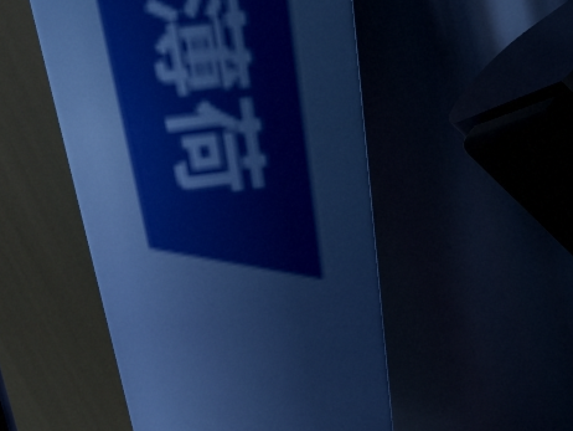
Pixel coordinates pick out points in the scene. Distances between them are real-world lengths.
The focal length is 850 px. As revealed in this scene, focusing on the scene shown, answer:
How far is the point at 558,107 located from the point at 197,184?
37 millimetres

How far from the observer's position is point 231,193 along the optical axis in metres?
0.085

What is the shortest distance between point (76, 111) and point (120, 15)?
1.0 cm

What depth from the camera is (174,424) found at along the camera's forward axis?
0.096 meters

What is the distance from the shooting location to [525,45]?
0.080m

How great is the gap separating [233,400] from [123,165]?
0.030 m

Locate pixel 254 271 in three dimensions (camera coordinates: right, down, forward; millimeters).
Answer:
(-3, 6, 89)

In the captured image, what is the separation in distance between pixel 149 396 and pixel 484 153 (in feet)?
0.150

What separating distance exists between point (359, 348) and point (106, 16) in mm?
44

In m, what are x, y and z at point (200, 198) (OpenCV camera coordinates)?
(-0.009, -0.002, 0.085)

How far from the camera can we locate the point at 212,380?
0.308 feet

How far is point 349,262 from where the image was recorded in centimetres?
8.9

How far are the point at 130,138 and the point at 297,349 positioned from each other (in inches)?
1.15

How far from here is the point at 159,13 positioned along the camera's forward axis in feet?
0.255

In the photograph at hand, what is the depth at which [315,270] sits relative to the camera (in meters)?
0.089

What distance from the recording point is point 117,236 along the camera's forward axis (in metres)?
0.086

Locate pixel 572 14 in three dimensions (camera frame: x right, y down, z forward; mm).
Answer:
(25, -18, 74)

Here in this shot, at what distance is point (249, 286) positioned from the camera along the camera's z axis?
0.089 meters
